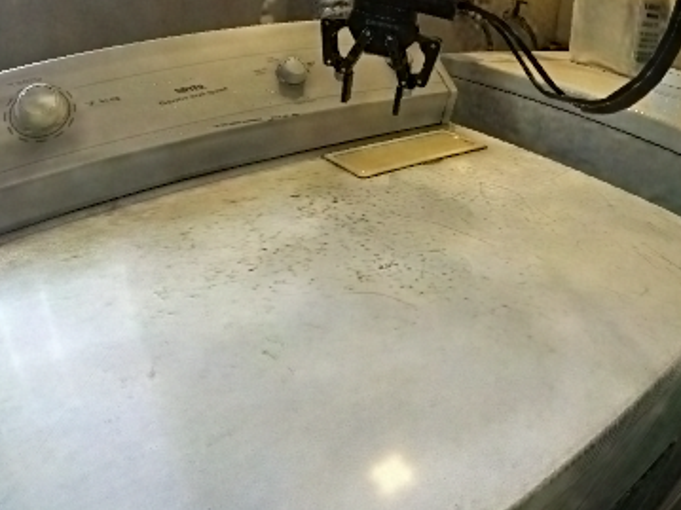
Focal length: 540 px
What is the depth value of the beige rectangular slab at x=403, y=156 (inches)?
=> 27.4
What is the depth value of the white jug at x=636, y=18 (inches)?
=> 33.5
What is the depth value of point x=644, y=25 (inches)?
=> 33.7
